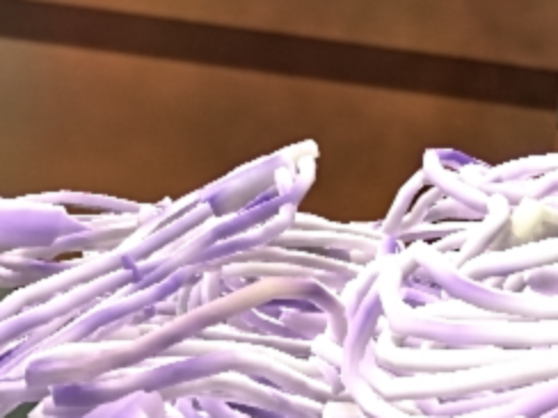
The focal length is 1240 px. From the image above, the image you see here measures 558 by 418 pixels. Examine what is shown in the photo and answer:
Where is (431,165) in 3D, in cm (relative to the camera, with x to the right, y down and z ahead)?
(2.6, -0.8, 21.5)

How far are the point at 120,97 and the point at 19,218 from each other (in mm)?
137

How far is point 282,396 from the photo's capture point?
200 millimetres

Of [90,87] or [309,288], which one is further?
[90,87]

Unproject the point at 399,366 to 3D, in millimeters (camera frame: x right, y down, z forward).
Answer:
(17, 22, 175)

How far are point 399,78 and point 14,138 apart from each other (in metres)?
0.12

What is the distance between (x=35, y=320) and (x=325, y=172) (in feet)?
0.67

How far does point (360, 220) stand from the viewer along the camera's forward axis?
396 mm

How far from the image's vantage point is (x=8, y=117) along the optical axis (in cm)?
38.9

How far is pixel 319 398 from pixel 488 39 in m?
0.21

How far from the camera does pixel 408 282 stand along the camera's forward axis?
224 millimetres

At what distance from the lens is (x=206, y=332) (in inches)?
10.05

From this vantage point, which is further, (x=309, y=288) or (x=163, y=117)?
(x=163, y=117)

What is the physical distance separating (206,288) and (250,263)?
18 mm

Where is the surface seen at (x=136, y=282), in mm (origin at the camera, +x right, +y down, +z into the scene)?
(-25, 13, 221)

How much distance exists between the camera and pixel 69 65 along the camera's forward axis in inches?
15.26

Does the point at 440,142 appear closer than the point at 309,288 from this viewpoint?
No

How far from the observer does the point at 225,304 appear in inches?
6.92

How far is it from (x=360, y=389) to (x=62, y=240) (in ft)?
0.32

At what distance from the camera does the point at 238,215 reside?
0.23 meters

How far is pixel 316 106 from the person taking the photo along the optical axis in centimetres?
39.1
